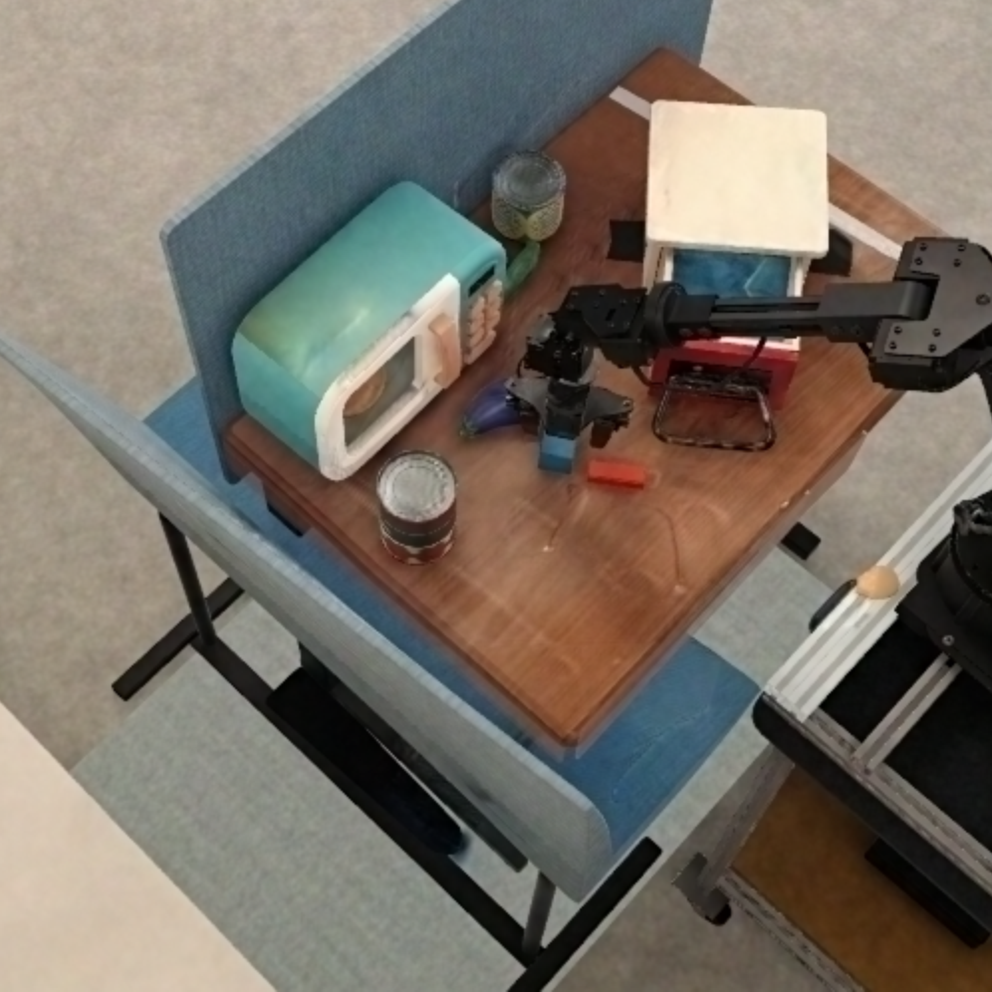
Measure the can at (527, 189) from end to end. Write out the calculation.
True size ≈ 8.4 cm
Opposite edges: (525, 242), (530, 149)
Apparent size = √((530 - 525)² + (242 - 149)²) = 93 px
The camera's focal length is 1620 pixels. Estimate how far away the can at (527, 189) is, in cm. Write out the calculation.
Distance = focal length · true size / apparent size = 1620 · 8.4 / 93 = 146.3 cm
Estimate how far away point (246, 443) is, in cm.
138.5
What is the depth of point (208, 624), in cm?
194.7
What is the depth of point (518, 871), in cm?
185.4
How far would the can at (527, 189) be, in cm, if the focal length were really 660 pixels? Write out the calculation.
Distance = focal length · true size / apparent size = 660 · 8.4 / 93 = 59.6 cm
